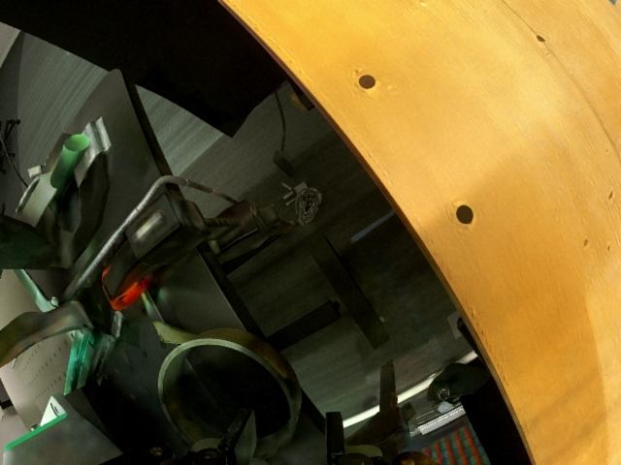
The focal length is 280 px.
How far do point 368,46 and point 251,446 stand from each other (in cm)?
20.7

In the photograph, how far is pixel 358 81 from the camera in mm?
126

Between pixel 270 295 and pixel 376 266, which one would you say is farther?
pixel 270 295

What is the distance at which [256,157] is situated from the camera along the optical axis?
1.05 m

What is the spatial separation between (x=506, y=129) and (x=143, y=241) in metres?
0.19

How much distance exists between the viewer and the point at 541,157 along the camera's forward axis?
10.6 cm

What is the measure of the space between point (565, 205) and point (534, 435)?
146mm

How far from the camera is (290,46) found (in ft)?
0.43

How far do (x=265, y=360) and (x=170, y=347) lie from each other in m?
0.07

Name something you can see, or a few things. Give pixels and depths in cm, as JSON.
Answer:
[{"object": "green cylinder", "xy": [76, 149], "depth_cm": 16.4}, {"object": "tape roll core", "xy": [191, 427], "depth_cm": 13.8}]

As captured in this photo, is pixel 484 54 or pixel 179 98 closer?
pixel 484 54

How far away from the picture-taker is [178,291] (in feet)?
0.56

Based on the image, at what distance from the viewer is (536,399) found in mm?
108

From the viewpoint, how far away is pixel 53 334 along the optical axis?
125mm

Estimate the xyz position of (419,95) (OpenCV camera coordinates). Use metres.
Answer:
(0.054, -0.067, 0.120)

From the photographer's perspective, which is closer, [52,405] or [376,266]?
[52,405]

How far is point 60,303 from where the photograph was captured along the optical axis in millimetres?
148

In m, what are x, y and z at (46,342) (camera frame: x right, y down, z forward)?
(-0.314, 0.131, 0.209)
